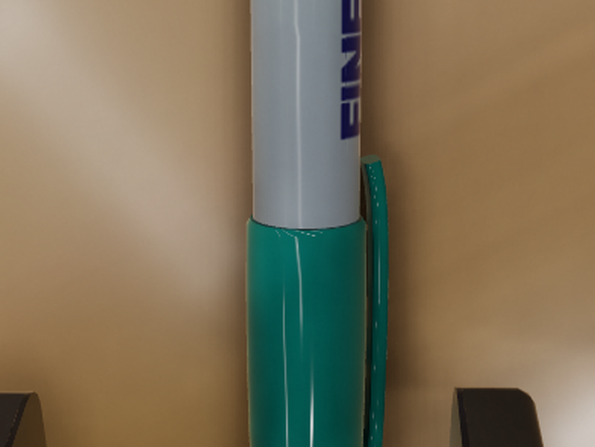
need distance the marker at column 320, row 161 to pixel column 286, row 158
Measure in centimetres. Around 0.3 cm, point to point.
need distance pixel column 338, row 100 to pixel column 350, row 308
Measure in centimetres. Around 2.0 cm, point to point.
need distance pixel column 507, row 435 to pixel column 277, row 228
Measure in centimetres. Around 3.2 cm, point to point.
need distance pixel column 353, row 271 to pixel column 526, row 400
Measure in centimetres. Around 2.5 cm, point to point.
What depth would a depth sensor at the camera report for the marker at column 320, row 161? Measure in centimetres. Its depth is about 12.0 cm.
